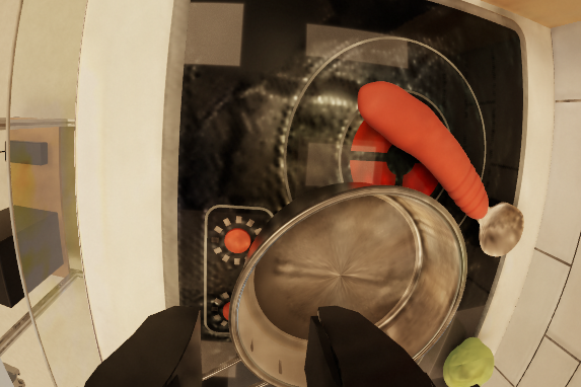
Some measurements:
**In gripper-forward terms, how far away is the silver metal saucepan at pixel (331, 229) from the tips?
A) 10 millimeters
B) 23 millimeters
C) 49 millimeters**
C

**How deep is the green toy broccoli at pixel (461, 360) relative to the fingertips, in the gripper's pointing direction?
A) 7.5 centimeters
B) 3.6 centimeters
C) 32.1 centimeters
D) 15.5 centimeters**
B

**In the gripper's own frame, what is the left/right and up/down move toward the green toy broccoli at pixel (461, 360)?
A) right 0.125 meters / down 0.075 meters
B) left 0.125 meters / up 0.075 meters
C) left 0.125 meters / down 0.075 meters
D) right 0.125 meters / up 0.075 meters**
A

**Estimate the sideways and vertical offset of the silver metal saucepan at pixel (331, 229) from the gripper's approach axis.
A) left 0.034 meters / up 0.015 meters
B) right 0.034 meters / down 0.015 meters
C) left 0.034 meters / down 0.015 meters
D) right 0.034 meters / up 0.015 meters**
D

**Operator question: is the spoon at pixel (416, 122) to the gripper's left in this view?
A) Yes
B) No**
B

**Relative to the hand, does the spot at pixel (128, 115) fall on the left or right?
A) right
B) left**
B

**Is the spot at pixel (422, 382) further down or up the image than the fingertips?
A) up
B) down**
B

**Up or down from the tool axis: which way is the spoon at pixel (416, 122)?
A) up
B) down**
A

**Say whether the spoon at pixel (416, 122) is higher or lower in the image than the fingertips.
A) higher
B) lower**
A

